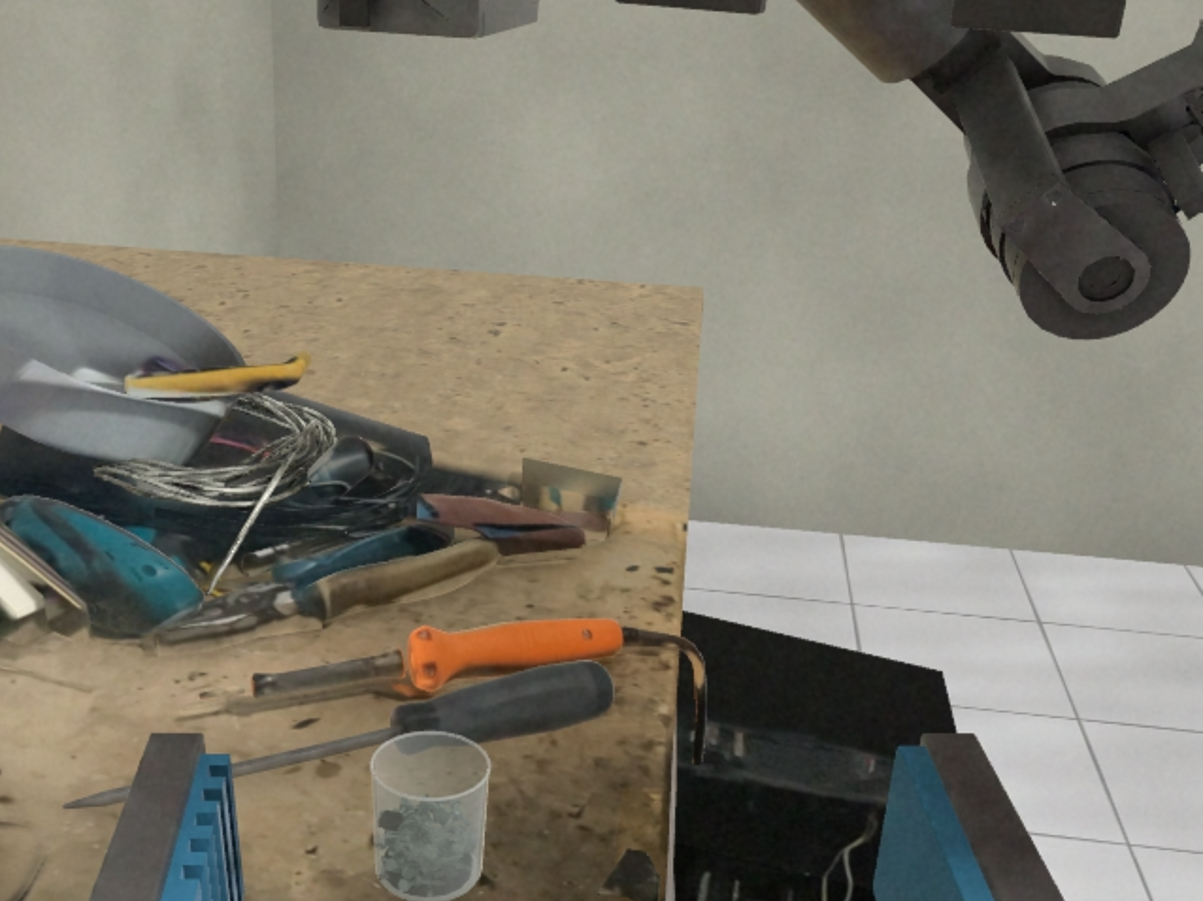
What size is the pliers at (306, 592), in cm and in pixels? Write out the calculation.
Physical span ≈ 19.5 cm
Endpoints: (153, 636), (488, 541)
Apparent span = √((488 - 153)² + (636 - 541)²) = 348 px
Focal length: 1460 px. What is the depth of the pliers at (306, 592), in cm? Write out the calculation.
Depth = focal length · physical span / apparent span = 1460 · 19.5 / 348 = 81.8 cm
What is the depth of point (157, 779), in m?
0.154
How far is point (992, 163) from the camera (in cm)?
56.8
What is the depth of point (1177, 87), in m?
0.564
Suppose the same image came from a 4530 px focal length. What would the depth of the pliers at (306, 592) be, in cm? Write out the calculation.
Depth = focal length · physical span / apparent span = 4530 · 19.5 / 348 = 253.8 cm
